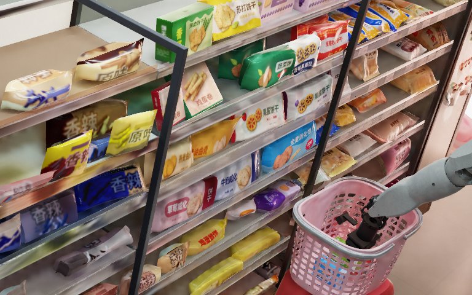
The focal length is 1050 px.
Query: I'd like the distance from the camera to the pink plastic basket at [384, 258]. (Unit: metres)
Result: 3.20m
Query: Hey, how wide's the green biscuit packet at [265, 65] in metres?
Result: 0.10m
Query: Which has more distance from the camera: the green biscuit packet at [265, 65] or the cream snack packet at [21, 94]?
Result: the green biscuit packet
